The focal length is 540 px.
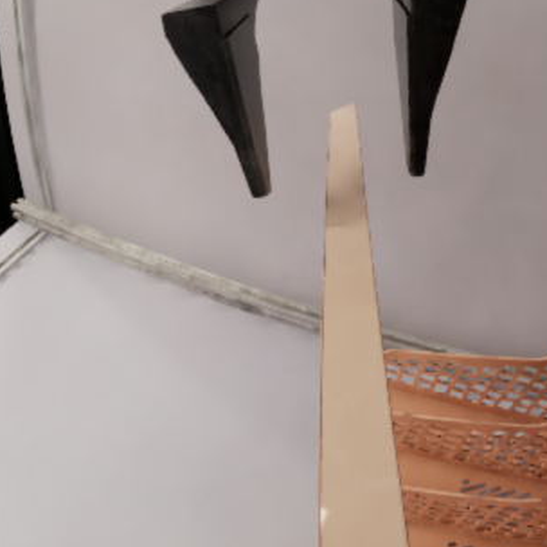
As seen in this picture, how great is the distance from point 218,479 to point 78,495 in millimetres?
180

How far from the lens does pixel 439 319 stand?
77.1 centimetres

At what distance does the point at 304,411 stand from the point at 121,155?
46.9 cm

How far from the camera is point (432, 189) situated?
640 millimetres

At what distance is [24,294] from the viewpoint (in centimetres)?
86.7

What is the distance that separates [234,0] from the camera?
198 mm

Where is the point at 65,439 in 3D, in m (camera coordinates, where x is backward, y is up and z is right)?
(-0.682, -0.230, -0.283)

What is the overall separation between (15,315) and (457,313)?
69.3 centimetres

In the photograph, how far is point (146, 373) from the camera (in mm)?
778

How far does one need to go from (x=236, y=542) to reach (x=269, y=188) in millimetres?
527

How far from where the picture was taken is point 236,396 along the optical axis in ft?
2.493

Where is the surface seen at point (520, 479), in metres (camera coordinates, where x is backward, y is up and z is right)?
(-0.571, -0.258, 0.280)

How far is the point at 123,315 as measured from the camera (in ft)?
2.809

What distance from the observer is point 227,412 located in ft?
2.424

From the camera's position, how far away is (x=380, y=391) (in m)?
0.126

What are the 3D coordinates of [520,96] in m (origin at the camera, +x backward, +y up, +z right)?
(-0.521, 0.189, 0.267)
